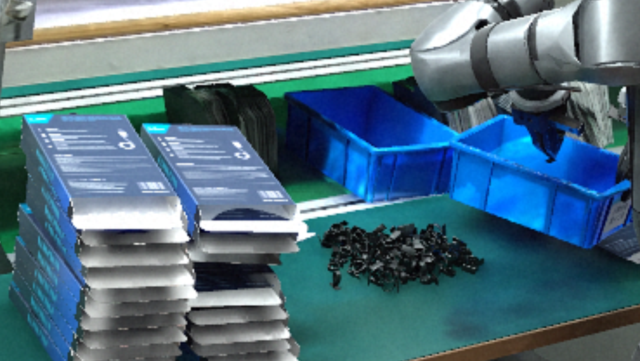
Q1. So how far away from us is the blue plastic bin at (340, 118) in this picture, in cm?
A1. 268

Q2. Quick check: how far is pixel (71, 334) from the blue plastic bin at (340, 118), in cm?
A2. 74

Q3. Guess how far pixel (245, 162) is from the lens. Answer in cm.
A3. 215

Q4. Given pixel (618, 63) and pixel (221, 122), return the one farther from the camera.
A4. pixel (221, 122)

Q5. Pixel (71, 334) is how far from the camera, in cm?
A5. 202

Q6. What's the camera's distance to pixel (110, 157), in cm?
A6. 203

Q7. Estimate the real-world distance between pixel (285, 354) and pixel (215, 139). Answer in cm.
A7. 22

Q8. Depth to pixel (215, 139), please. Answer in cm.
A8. 218

